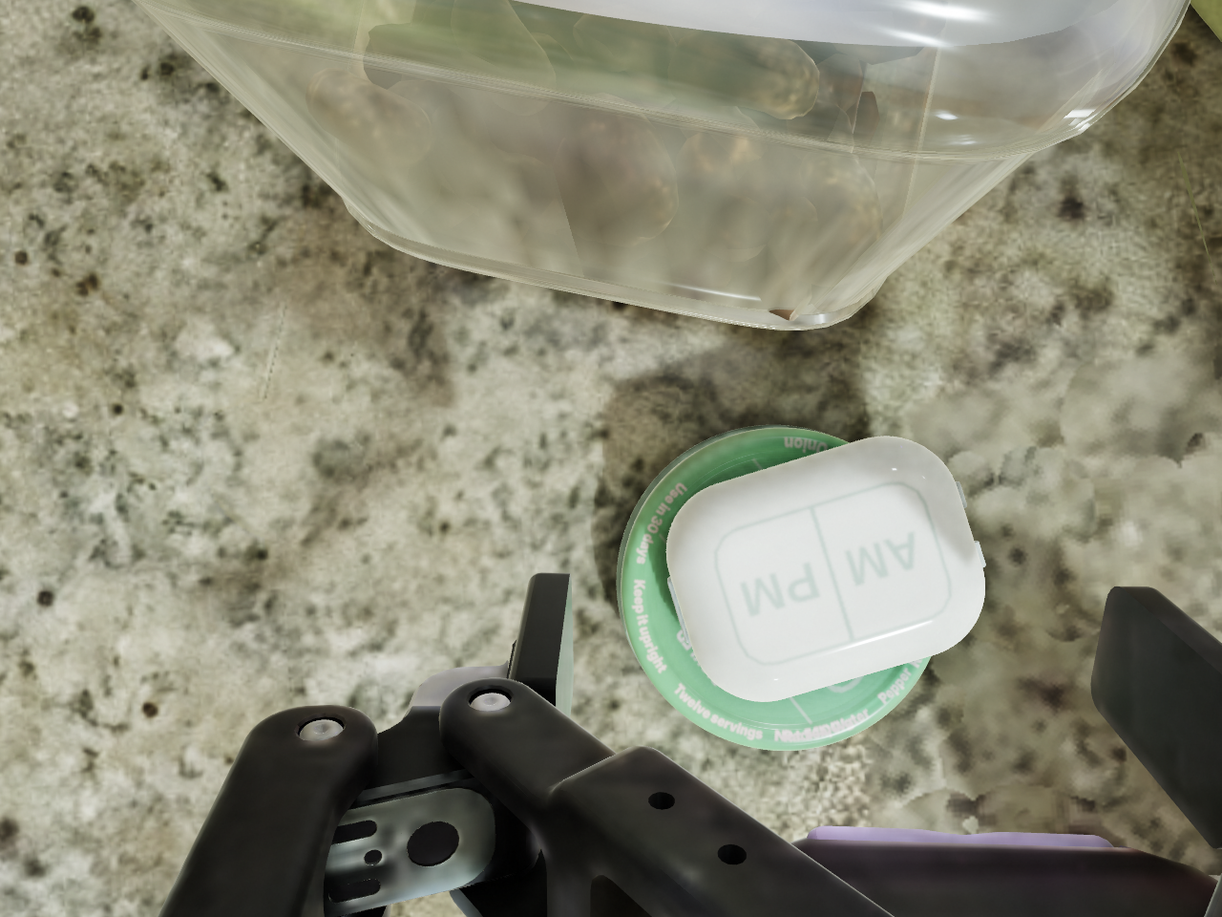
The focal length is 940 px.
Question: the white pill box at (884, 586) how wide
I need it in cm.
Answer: approximately 6 cm

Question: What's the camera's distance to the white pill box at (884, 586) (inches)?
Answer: approximately 7 in

